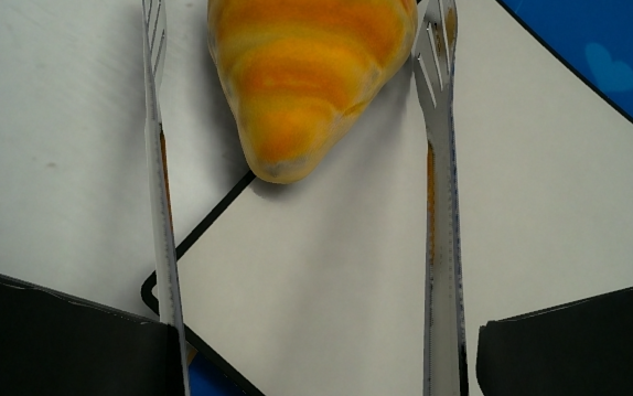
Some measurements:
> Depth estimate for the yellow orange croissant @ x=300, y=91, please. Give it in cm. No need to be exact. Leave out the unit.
16
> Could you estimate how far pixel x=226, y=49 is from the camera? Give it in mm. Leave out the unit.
175
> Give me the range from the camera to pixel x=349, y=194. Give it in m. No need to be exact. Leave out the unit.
0.20
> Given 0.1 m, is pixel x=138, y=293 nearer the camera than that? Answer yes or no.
no
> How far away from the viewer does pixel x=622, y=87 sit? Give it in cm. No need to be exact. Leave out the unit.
28
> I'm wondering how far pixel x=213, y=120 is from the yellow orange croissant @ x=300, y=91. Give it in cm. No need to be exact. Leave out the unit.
6
